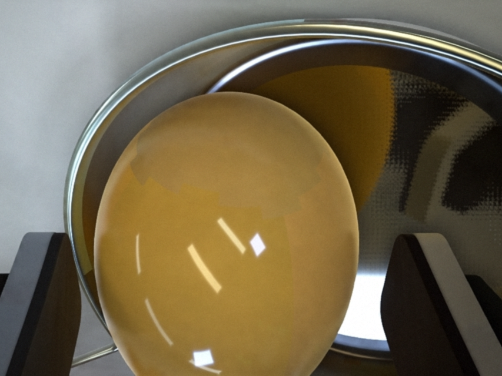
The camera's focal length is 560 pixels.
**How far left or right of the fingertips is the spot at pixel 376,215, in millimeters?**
Right: 29 millimeters.

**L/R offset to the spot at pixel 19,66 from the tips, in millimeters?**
Left: 45 millimeters.

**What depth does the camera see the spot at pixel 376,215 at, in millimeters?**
110 millimeters.

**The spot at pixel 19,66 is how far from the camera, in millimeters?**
125 millimeters.

